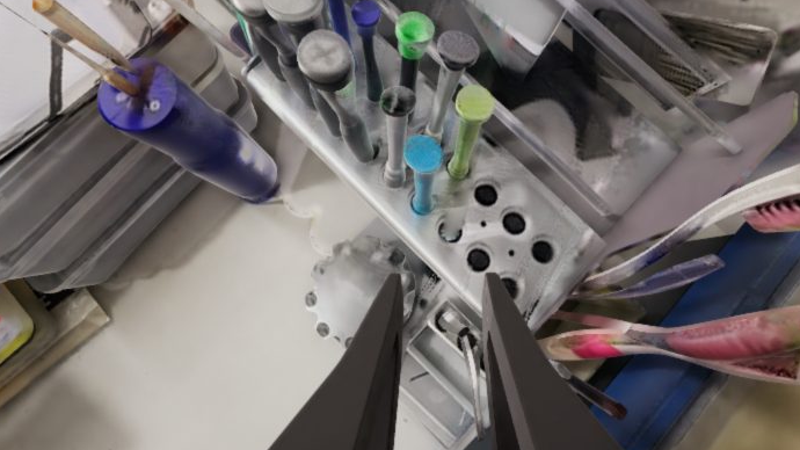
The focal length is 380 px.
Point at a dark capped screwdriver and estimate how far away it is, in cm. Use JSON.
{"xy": [460, 57], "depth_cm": 13.5}
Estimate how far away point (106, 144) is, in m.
0.20
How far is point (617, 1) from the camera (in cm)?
18.5
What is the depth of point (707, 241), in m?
0.21
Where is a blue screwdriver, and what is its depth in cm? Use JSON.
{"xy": [424, 162], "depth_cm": 12.8}
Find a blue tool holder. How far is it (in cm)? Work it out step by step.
Location: (180, 121)
Endpoints: (126, 135), (168, 67)
Apparent size = sqrt((168 - 126)^2 + (135 - 67)^2) = 80 px
Actual size ≈ 3.6 cm
Distance from the camera = focal length * actual size / apparent size = 380 * 3.6 / 80 = 17.1 cm
